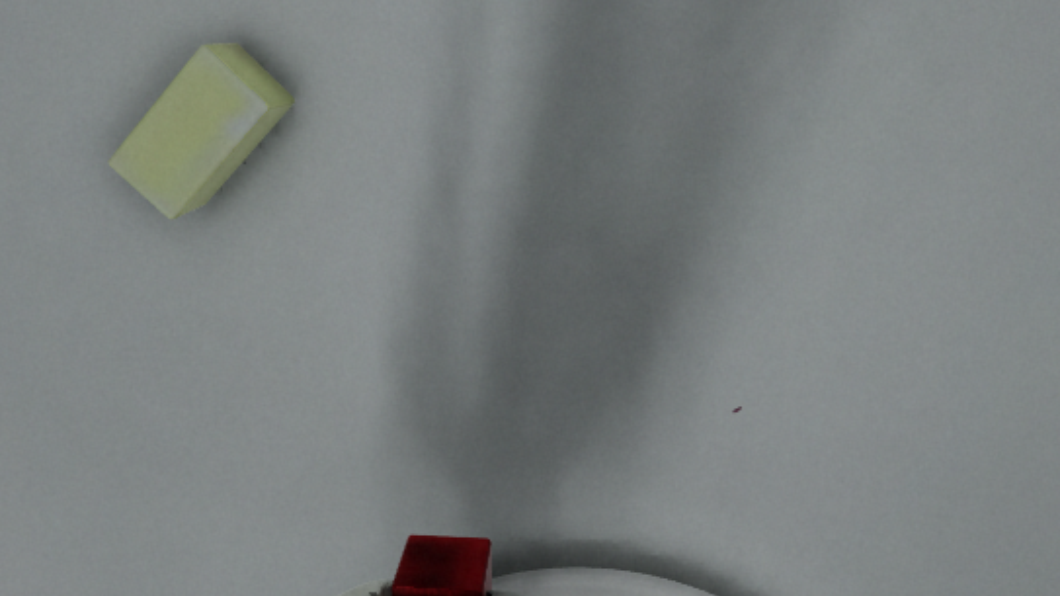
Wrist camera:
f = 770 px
1. Tell me if the pale yellow block is wider than 1 cm.
Yes
2. How far is the pale yellow block from me, looking through this camera? In centimetres, please.
18.4 cm
3. How long is the pale yellow block please? In centimetres, please.
4.4 cm
